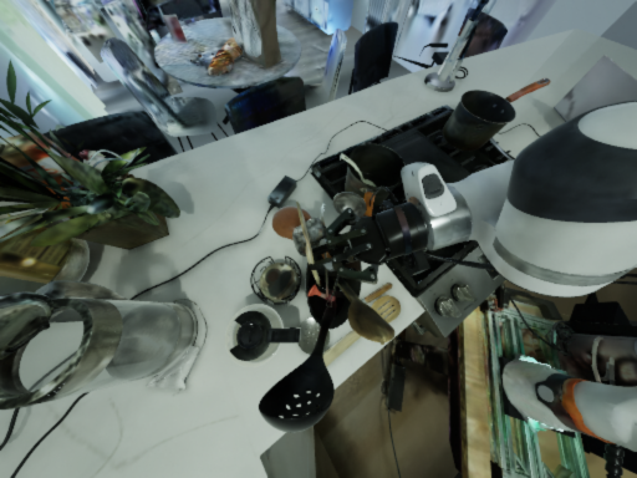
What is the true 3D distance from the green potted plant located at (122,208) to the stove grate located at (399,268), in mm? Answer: 738 millimetres
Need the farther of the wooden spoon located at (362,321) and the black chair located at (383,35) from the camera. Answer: the black chair
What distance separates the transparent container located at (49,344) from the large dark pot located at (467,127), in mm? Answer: 1197 millimetres
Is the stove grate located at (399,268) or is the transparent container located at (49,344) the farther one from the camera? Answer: the stove grate
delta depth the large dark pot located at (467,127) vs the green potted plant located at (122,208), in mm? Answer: 224 millimetres
